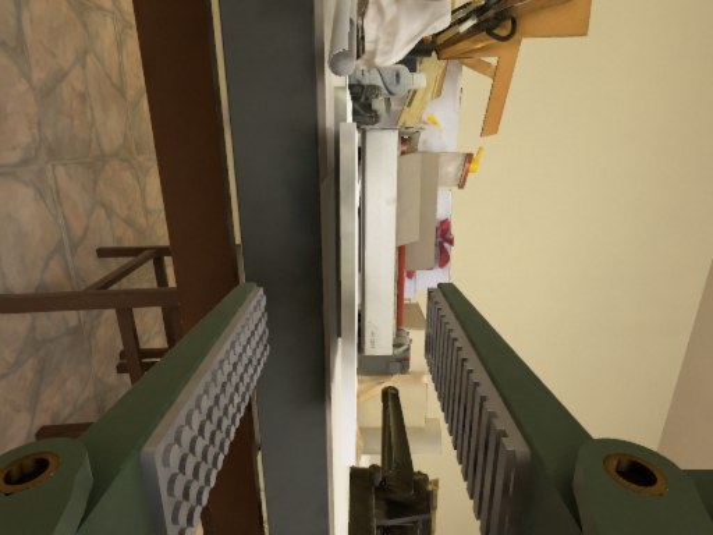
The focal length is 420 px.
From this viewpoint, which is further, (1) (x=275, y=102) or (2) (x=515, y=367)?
(1) (x=275, y=102)

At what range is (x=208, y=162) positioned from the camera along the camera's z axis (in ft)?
2.107

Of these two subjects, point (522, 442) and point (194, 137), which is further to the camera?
point (194, 137)

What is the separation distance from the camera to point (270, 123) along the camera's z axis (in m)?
0.140

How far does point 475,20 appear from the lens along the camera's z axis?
620 millimetres

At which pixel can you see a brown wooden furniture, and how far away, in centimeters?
(112, 300), 94.8 centimeters

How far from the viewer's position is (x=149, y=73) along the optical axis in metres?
0.602

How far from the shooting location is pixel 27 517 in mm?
40

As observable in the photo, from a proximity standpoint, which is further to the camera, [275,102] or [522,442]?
[275,102]

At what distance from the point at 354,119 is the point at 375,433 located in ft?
2.575

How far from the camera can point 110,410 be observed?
0.206 ft

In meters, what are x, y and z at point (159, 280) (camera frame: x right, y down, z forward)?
(-0.637, 0.043, 1.348)

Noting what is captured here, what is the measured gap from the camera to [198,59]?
596mm

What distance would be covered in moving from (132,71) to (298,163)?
170.7 centimetres

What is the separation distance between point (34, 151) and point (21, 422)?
667 mm

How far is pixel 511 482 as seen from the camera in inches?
2.26

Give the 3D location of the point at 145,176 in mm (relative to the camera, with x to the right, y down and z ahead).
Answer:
(-805, -348, 1592)

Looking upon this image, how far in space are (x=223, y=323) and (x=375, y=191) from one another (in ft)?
1.750
